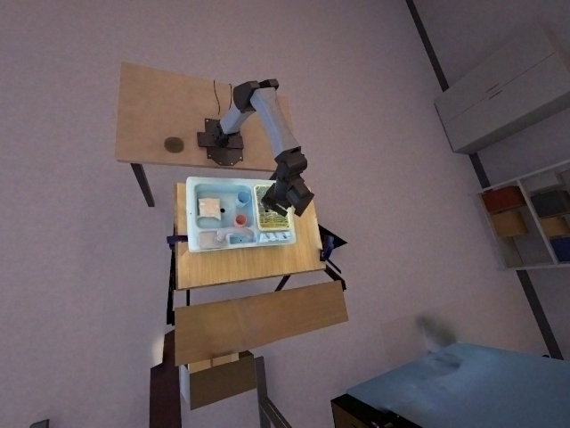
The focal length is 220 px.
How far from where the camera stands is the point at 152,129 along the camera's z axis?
3.005 ft

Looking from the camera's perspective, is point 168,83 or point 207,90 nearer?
point 168,83

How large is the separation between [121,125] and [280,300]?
2.957 ft

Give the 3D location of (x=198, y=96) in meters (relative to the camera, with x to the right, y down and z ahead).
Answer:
(-0.405, -0.546, 1.047)

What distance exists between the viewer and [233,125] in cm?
81.0

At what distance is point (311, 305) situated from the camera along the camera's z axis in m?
0.82

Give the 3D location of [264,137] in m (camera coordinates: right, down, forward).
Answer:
(-0.101, -0.382, 1.126)

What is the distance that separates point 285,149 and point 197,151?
52.7 cm

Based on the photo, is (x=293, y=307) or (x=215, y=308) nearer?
(x=215, y=308)

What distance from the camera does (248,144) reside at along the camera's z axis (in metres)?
1.08

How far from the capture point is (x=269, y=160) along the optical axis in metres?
1.09

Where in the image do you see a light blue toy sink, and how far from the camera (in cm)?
[214,229], 76.7 cm

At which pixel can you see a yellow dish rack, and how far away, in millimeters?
(270, 226), 889 millimeters

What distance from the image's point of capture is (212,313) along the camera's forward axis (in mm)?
692

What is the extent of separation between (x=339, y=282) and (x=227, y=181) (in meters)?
0.59

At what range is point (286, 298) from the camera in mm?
797

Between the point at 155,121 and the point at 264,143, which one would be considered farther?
the point at 264,143

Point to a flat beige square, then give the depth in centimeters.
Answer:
[207,209], 82.0 centimeters

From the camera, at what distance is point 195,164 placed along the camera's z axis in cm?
94.2

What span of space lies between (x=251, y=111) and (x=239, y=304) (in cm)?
62.8
